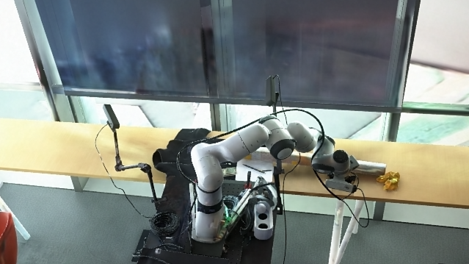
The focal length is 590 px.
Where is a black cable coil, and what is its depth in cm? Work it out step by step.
Pixel: (163, 232)
Endpoints: (148, 224), (179, 224)
Span in the image = 179 - 148 = 31 px
Actual span ≈ 15.1 cm
Distance from the camera = focal length * actual span / span in the image = 590 * 15.1 / 31 = 287.4 cm
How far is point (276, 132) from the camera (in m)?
2.540
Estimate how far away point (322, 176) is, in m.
3.156
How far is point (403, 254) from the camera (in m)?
3.584
